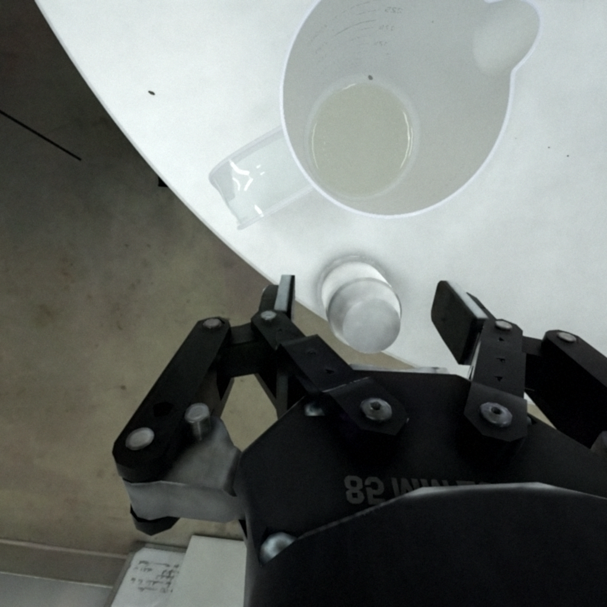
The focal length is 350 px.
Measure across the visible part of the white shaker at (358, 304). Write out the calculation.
True size ≈ 3.7 cm
Edge pixels: (327, 321), (392, 288)
Apparent size = sqrt((392 - 327)^2 + (321 - 288)^2) = 73 px
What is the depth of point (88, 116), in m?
0.87
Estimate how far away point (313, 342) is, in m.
0.10
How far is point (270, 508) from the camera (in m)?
0.07
